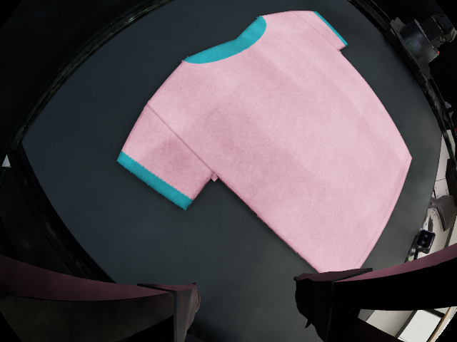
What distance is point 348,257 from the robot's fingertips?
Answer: 242 mm
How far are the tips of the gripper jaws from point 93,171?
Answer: 216 mm
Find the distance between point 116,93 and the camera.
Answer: 196 mm
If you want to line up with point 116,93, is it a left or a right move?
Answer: Left
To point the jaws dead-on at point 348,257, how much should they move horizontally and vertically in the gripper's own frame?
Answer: 174 mm to the right / 61 mm down
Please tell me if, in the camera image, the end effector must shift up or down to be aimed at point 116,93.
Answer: Up
